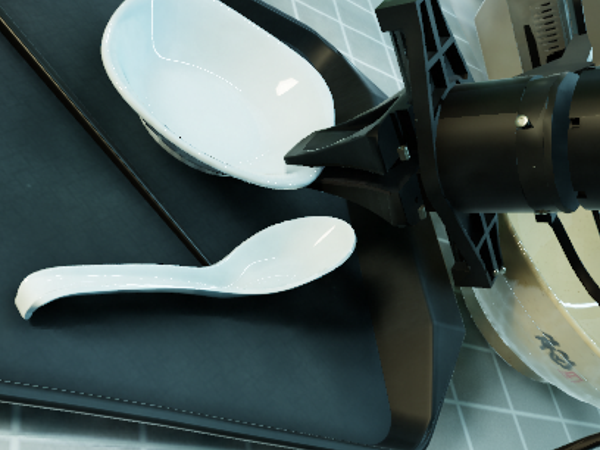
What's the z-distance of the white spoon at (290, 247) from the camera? 36.1 cm, roughly.
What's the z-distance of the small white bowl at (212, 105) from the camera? 40.0 cm, roughly.
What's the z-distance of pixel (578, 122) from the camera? 28.3 cm, roughly.
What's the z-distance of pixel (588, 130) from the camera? 27.7 cm, roughly.
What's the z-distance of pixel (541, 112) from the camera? 29.0 cm, roughly.
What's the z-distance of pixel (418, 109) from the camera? 31.2 cm, roughly.
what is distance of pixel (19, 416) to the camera Looks like 24.9 cm.
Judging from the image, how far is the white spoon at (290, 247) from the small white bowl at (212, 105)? It's about 9.5 cm.
